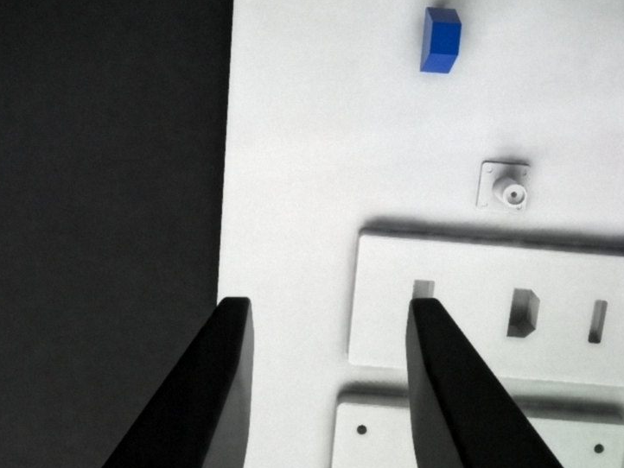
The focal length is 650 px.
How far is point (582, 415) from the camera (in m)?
0.250
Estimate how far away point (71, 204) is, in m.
0.245
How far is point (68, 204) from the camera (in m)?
0.245
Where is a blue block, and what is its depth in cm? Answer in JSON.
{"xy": [441, 31], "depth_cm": 20.0}
